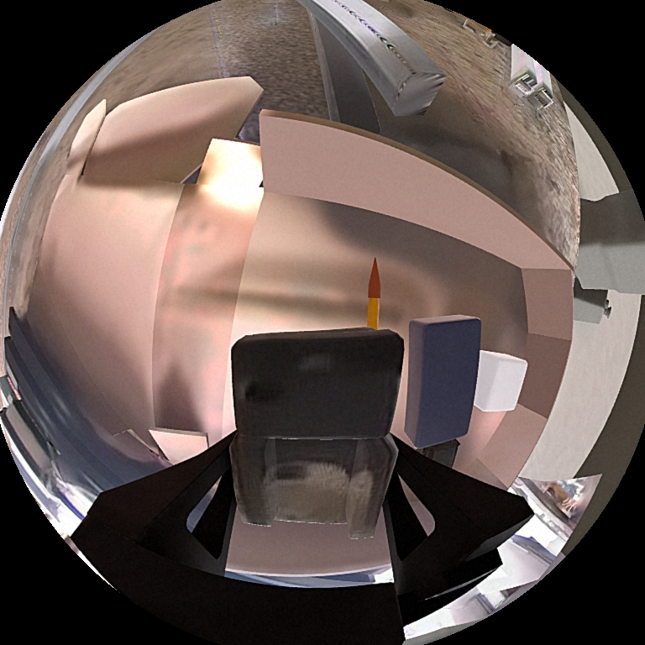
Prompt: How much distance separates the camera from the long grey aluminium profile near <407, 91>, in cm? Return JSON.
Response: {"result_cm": 7.5}

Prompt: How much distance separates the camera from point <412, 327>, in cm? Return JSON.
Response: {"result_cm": 14.3}

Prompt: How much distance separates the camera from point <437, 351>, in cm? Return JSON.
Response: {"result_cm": 12.8}

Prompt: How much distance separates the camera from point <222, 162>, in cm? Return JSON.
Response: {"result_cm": 11.5}

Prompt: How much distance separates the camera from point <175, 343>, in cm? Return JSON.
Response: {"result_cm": 14.7}

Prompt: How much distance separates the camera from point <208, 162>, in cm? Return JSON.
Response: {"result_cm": 11.5}

